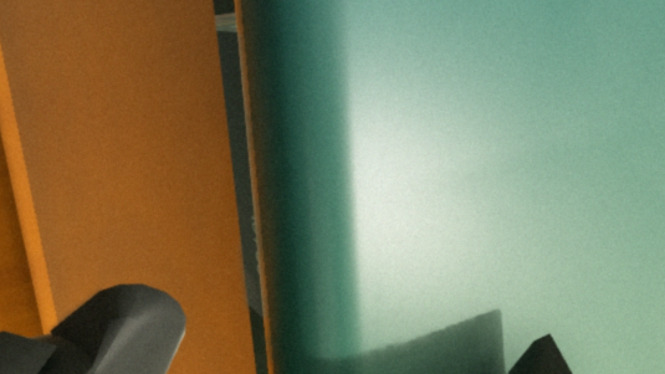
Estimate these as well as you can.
Q: Say which is nearer to the lens: the spot at [62, 261] or the spot at [80, 155].
A: the spot at [80, 155]
Q: How far does the spot at [119, 275] lie from the point of view of this shot?
A: 18.8 centimeters
Q: From the camera, how far is the spot at [271, 143]?
A: 7.3 centimeters
Q: Answer this for the image: the spot at [496, 1] closer to the camera than the spot at [617, 183]?
A: yep
Q: depth from camera for the spot at [543, 213]
A: 9.2 centimeters
Q: Distance, the spot at [496, 1] to the spot at [617, 183]?
A: 3.7 centimeters
Q: What is the Euclidean distance between the spot at [62, 261] and the spot at [119, 275]?
A: 7.3 centimeters
